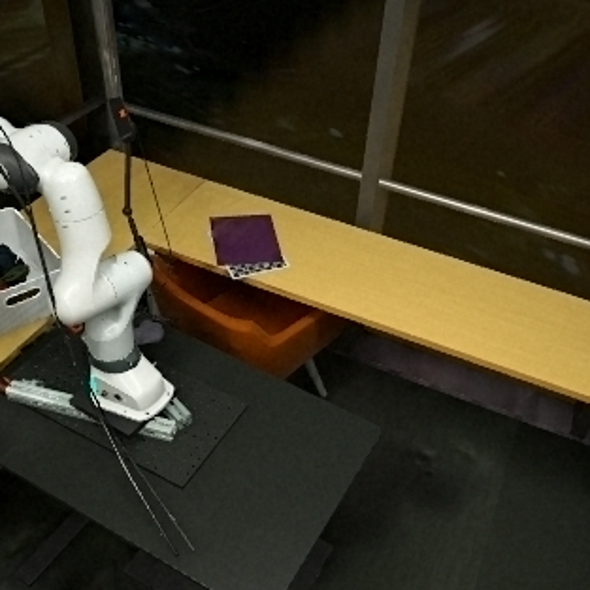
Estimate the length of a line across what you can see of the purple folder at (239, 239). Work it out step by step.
Actual span ≈ 22.8 cm
Opposite edges: (213, 241), (276, 237)
Span in pixels = sqrt((276 - 213)^2 + (241 - 237)^2) = 63 px
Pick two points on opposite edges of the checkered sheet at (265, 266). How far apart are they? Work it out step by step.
Actual span ≈ 20.5 cm
Opposite edges: (230, 272), (288, 263)
Span in pixels = sqrt((288 - 230)^2 + (272 - 263)^2) = 59 px
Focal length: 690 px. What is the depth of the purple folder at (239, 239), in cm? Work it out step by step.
Depth = focal length * actual span / span in pixels = 690 * 22.8 / 63 = 249.7 cm
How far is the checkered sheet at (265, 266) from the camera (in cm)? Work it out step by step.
Depth = focal length * actual span / span in pixels = 690 * 20.5 / 59 = 239.7 cm
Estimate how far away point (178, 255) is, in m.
2.399
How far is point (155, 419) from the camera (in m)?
1.774
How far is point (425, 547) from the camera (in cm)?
246.4
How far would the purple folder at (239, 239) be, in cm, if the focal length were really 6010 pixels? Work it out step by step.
Depth = focal length * actual span / span in pixels = 6010 * 22.8 / 63 = 2175.0 cm
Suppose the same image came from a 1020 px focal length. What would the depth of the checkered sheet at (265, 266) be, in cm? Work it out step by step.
Depth = focal length * actual span / span in pixels = 1020 * 20.5 / 59 = 354.4 cm
